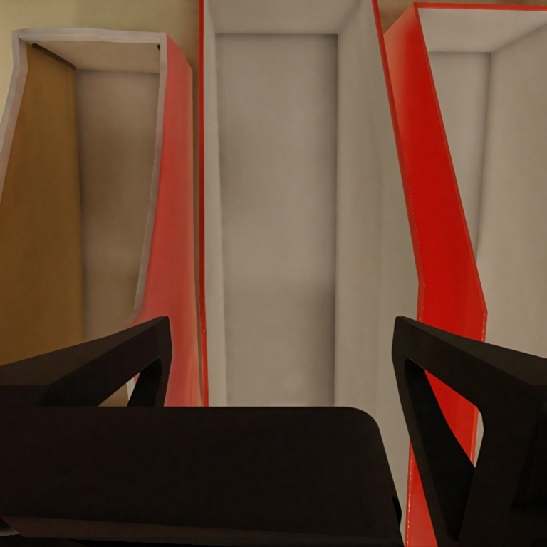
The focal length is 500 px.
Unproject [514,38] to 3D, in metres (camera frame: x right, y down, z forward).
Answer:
(0.201, -0.196, 0.416)

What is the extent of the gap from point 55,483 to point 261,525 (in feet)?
0.09

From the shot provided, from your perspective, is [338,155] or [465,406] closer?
[465,406]

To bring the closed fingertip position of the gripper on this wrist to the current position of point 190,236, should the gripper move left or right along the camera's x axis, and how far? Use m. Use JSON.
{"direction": "left", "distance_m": 0.079}

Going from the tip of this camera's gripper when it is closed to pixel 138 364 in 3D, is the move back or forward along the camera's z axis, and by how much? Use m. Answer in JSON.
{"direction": "back", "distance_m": 0.034}

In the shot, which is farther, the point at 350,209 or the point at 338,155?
the point at 338,155

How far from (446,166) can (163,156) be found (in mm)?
180

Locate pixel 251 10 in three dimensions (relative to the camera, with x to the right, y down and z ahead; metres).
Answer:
(-0.017, -0.204, 0.386)

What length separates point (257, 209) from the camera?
477 mm

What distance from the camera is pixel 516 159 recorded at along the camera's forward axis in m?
0.42

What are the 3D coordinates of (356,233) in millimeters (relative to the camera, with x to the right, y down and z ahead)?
(66, -32, 394)

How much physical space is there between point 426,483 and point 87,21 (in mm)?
467

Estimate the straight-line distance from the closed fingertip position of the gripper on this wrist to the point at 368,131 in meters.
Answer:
0.23

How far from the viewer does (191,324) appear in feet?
1.52

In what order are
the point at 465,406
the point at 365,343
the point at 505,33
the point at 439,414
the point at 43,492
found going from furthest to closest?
the point at 505,33 > the point at 365,343 > the point at 465,406 > the point at 439,414 > the point at 43,492

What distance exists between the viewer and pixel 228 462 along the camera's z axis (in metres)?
0.07

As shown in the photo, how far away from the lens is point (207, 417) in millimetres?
73

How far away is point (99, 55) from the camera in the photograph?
395 millimetres

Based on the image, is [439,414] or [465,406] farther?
[465,406]

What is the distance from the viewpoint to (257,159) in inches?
18.43

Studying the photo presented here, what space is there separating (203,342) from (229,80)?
29.2 centimetres

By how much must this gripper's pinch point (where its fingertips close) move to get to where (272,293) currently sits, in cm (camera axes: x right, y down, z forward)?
(-0.4, 0.1, 33.7)

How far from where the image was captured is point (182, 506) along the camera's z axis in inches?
2.39

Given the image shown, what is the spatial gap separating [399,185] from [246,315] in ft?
0.83

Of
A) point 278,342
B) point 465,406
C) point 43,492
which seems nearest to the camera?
point 43,492

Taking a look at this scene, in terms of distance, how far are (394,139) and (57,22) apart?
335 millimetres

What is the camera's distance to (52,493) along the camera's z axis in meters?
0.07
